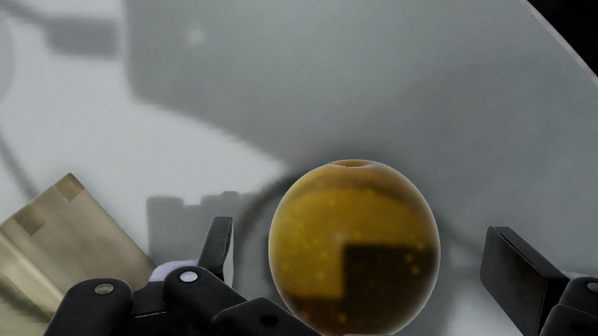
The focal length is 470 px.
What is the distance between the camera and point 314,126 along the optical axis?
0.180 meters

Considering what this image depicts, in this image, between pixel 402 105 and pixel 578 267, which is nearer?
pixel 402 105

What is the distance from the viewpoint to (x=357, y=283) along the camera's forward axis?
0.444ft

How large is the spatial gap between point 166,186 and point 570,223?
166mm

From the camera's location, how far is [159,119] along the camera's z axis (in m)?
0.177

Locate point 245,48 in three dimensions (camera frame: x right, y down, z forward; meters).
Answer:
(-0.019, -0.043, 0.170)

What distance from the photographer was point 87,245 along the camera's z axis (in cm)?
16.4

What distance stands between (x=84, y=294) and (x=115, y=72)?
95mm

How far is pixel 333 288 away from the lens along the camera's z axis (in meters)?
0.137

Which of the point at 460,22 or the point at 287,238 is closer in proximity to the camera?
the point at 287,238

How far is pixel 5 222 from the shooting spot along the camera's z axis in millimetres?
137

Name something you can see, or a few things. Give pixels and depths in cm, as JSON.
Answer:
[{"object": "yellow fruit", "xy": [354, 215], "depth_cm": 13.7}]

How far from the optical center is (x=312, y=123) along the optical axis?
18.0 cm

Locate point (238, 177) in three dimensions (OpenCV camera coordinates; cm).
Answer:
(-2.4, 0.4, 18.5)

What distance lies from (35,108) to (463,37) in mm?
161

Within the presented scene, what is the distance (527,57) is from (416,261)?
92 millimetres

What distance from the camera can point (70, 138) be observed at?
0.177 m
